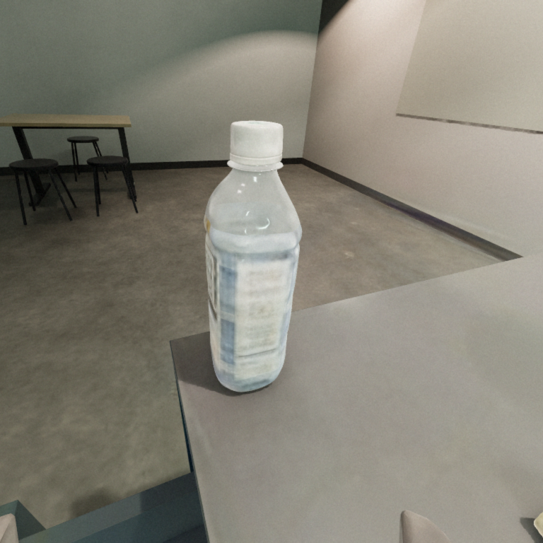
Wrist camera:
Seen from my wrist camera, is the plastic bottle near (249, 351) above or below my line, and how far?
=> 0.013 meters up.
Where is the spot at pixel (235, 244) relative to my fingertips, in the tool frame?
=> 0.002 meters right, 0.092 meters up, 0.072 meters forward.
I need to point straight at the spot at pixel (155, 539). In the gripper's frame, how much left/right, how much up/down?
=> 0.106 meters left, 0.258 meters down.
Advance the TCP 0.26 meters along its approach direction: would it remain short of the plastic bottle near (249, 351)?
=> No.
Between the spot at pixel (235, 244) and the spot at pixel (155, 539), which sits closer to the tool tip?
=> The spot at pixel (235, 244).
